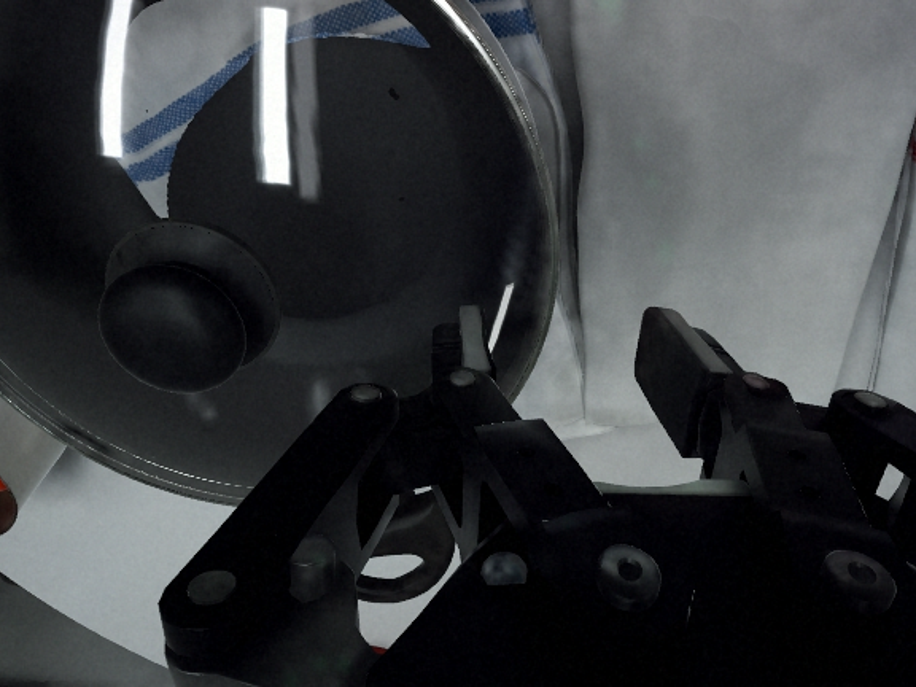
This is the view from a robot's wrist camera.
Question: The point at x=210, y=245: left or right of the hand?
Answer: Left for the point at x=210, y=245.

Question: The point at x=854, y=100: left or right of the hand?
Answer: Right for the point at x=854, y=100.

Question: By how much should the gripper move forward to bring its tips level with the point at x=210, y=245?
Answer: Estimated 40 millimeters.

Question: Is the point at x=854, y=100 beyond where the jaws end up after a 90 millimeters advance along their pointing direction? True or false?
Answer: true

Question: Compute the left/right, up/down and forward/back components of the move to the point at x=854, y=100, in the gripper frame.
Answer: You'd move 152 millimeters right, 44 millimeters up and 145 millimeters forward.

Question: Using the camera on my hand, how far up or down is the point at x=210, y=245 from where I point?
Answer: A correction of 13 millimeters up.

